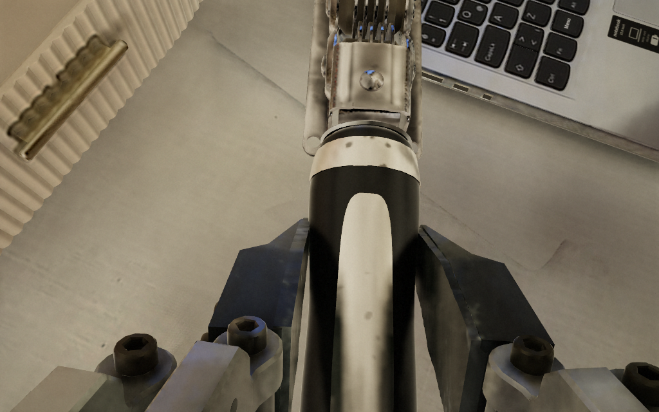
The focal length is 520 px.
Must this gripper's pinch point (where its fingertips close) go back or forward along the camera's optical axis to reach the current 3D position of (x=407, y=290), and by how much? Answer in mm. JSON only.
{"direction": "back", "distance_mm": 21}

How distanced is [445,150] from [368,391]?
0.724ft

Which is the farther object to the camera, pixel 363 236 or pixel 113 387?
pixel 363 236

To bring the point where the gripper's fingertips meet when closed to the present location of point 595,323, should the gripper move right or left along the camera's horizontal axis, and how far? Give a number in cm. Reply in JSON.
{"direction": "right", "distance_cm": 12.9}

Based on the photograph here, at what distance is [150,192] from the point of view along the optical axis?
289mm

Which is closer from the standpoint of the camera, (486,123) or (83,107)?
(83,107)

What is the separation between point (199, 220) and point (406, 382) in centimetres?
20.0

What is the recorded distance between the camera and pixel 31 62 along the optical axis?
17.1cm

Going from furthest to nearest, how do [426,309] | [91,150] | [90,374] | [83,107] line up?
[91,150]
[83,107]
[426,309]
[90,374]

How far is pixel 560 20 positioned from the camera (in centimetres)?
31.9

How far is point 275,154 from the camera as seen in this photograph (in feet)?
0.982

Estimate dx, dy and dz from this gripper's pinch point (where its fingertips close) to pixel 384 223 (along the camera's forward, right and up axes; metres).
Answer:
(-0.019, 0.004, 0.003)

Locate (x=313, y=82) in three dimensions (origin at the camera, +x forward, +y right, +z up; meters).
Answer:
(0.162, -0.005, 0.038)

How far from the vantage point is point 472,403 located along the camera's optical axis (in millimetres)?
81

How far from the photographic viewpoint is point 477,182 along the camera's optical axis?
29.7 cm

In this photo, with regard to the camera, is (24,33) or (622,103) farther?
(622,103)

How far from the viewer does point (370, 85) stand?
0.130 m

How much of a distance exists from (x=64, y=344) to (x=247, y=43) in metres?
0.200

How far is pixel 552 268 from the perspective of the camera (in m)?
0.280

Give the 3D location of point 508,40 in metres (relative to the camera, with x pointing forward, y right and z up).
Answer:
(0.312, 0.107, 0.099)

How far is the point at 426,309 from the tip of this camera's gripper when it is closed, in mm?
32

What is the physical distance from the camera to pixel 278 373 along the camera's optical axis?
0.227 ft

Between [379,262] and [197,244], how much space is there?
18.4 centimetres

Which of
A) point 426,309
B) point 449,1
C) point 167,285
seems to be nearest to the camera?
point 426,309

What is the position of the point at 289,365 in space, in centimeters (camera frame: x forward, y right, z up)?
(7.9, -0.6, -2.4)

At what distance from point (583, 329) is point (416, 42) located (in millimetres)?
185

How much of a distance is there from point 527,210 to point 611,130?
0.214ft
